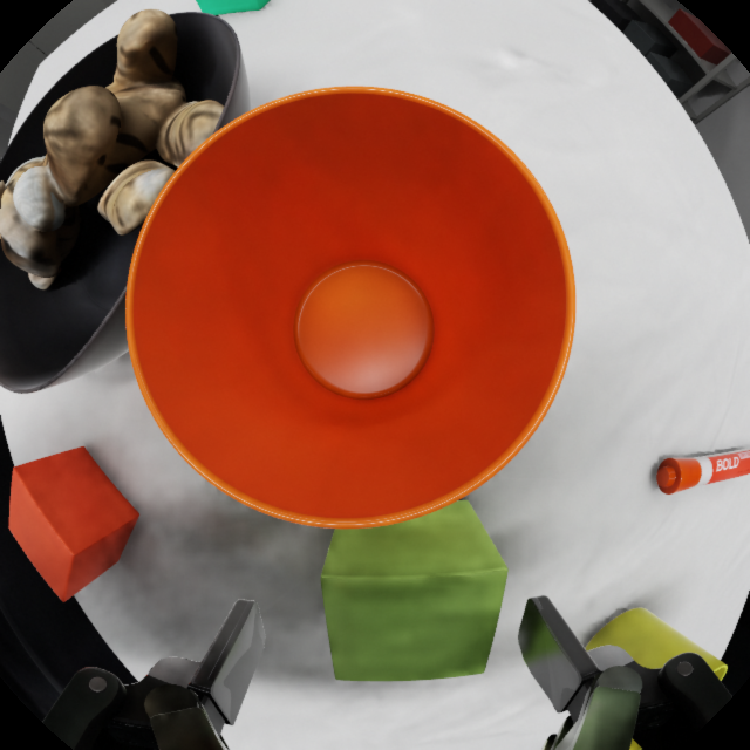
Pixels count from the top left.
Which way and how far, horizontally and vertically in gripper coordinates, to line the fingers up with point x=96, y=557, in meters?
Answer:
left 0.142, down 0.011
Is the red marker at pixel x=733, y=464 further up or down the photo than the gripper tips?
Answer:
up
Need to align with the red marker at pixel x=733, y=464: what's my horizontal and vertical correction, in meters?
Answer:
right 0.208, up 0.024
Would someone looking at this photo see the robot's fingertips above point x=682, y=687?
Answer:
yes
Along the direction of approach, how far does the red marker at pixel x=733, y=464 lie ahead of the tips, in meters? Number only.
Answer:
0.017
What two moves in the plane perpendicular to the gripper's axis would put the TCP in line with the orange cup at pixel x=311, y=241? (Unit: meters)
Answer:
left 0.027, up 0.121
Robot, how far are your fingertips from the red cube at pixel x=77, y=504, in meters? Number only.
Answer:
0.150
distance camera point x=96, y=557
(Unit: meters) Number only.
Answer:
0.104
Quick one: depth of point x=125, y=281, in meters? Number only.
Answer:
0.127
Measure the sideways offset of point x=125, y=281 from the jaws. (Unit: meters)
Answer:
left 0.128
